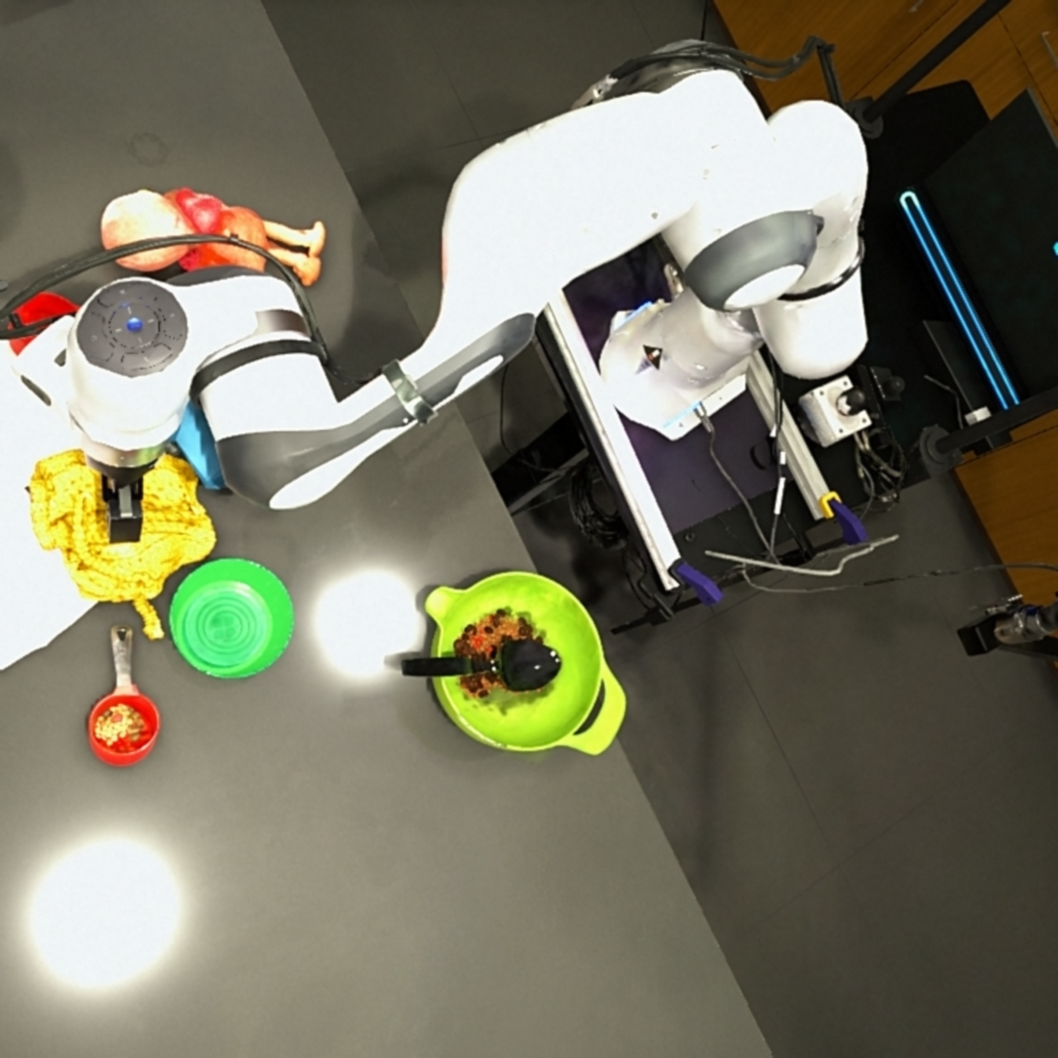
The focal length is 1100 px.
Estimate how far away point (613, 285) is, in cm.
151.3
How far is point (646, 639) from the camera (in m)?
2.364
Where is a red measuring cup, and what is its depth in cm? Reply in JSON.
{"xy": [128, 693], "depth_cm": 104.1}
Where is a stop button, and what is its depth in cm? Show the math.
Position in the image: (849, 402)
Edges: (802, 427), (867, 394)
Span in the image = √((867 − 802)² + (427 − 394)²) = 73 px
True span ≈ 10.5 cm
Distance = focal length × true span / span in the image = 1100 × 10.5 / 73 = 158.2 cm
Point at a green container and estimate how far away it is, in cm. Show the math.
Position in the image: (245, 616)
Edges: (169, 618), (293, 618)
Span in the image = 293 − 169 = 124 px
True span ≈ 11.9 cm
Distance = focal length × true span / span in the image = 1100 × 11.9 / 124 = 105.6 cm
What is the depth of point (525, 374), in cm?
241.2
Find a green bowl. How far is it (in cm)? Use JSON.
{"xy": [555, 605], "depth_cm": 121.6}
